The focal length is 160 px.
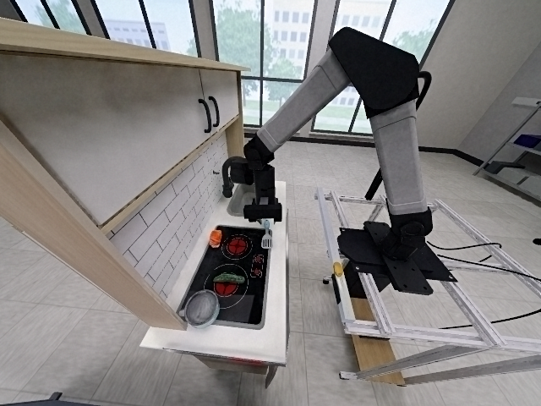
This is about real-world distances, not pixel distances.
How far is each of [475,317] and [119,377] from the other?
1.286 meters

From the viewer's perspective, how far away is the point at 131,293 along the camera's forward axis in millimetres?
222

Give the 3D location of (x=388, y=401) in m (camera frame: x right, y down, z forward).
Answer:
(0.522, 0.877, 0.710)

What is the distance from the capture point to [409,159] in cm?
26.6

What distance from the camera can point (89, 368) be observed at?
2.426ft

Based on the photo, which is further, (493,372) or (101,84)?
(493,372)

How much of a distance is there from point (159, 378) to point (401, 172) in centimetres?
120.6

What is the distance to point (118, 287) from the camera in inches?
8.33

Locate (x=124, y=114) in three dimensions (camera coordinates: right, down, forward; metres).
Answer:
(-0.156, -0.094, 0.172)

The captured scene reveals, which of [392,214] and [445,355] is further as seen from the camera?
[445,355]

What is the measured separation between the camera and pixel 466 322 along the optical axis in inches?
37.95

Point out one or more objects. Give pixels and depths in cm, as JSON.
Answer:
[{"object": "cupboard door", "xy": [221, 98], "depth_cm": 43.5}]

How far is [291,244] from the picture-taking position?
4.394 feet

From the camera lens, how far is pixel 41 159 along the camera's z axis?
0.115 meters

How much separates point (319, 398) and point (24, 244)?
2203 millimetres

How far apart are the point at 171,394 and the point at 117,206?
1008 mm

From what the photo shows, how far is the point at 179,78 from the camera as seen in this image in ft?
0.836

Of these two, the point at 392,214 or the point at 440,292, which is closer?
the point at 392,214
